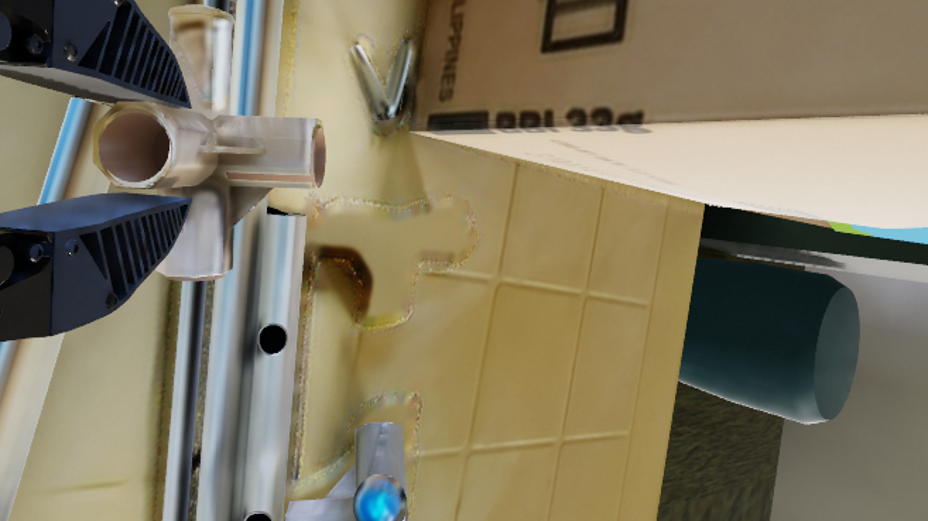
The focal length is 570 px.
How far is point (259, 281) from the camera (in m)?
0.252
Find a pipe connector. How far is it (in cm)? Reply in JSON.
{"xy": [225, 158], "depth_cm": 19.8}
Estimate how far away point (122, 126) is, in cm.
17.3
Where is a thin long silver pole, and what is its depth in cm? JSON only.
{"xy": [174, 507], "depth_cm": 24.5}
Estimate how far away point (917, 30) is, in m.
0.151
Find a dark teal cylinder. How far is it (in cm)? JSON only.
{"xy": [769, 311], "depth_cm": 169.7}
